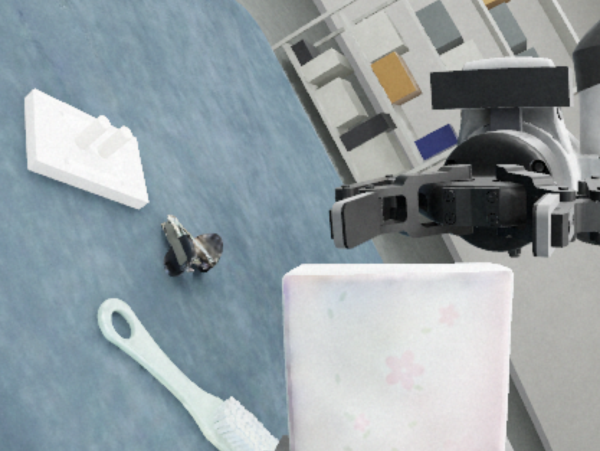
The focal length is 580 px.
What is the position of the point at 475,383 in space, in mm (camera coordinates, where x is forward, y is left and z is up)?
(122, -39, -35)

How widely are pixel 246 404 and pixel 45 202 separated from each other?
0.20m

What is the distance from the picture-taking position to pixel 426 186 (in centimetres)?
32.1

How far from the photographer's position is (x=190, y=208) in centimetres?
47.1

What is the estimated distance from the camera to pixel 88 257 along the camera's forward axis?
338mm

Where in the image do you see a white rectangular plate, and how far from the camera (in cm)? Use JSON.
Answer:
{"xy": [92, 166], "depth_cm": 36.7}

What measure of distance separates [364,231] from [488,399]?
0.17m

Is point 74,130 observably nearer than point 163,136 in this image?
Yes

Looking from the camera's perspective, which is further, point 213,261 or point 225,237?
point 225,237

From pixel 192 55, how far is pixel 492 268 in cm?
56.1

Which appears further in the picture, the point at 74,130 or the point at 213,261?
the point at 213,261

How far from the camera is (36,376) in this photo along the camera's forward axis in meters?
0.26

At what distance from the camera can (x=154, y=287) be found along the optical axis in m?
0.38

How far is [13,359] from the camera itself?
25.5 cm

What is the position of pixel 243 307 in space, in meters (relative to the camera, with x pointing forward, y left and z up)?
(0.466, 0.046, -0.066)

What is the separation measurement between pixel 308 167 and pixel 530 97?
0.47m

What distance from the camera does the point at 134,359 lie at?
1.079ft

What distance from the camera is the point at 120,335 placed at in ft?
1.08

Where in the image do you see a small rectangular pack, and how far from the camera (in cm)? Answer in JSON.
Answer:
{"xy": [386, 424], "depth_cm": 12.5}
